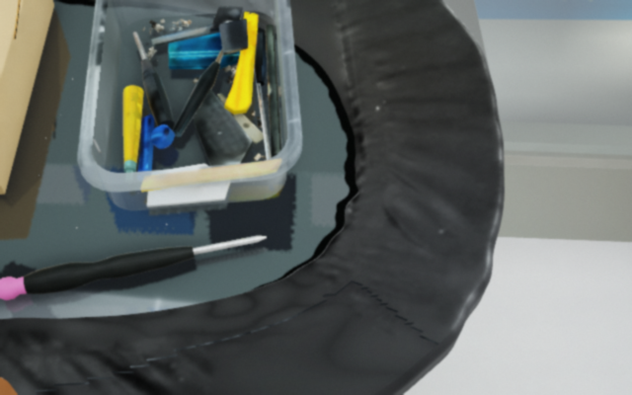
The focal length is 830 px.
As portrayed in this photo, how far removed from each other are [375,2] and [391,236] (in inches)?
7.40

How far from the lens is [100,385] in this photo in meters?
0.406

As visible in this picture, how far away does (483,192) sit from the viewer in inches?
18.59

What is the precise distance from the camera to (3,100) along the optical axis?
1.538 feet

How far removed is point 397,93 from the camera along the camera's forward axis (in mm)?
515

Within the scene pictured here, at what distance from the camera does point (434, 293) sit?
43.4 centimetres

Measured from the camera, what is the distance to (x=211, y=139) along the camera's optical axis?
1.602 ft

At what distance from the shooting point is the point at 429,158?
48.6 centimetres

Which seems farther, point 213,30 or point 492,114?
point 213,30

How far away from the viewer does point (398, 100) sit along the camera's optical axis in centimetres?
51.2

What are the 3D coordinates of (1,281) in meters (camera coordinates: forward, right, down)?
(0.427, -0.162, 0.043)

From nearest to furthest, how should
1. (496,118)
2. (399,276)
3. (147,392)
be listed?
(147,392)
(399,276)
(496,118)

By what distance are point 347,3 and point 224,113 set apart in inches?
4.99

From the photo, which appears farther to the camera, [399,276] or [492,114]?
[492,114]

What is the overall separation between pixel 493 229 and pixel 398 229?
0.052 metres

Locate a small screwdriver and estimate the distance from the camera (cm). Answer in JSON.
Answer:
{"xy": [138, 260], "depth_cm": 43.6}

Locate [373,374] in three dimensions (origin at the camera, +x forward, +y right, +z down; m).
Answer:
(0.410, 0.029, 0.088)

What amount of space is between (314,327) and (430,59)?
202 mm
